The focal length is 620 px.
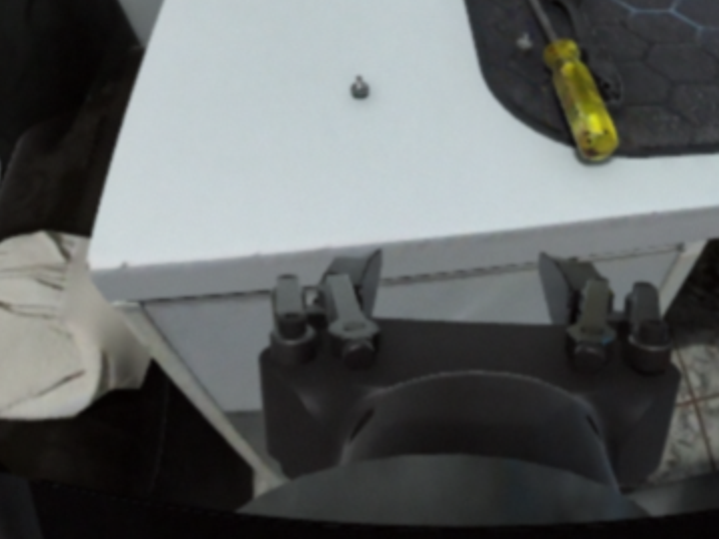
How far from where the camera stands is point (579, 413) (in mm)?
98

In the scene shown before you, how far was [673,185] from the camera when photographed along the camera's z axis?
30.7cm

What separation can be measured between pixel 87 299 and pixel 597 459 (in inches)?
20.22

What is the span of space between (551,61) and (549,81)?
0.015 meters

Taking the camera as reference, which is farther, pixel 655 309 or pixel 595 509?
pixel 655 309

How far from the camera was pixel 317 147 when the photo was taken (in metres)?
0.342

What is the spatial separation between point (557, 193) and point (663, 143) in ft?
0.256

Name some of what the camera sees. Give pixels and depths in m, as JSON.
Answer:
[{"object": "yellow handled screwdriver", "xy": [591, 145], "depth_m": 0.301}]

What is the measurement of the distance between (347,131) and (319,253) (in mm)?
82

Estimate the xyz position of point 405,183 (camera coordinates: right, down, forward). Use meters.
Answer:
(0.024, -0.045, 0.322)

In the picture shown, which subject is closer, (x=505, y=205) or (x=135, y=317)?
(x=505, y=205)

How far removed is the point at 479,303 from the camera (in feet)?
1.178

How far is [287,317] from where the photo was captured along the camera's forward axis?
0.434ft

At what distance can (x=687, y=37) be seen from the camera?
37.4 cm

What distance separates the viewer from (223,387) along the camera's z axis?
440mm

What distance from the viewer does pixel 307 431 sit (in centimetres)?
12.2

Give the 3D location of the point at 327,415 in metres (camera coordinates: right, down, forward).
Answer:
(-0.006, 0.028, 0.118)

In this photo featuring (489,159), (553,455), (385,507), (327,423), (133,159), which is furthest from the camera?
(133,159)
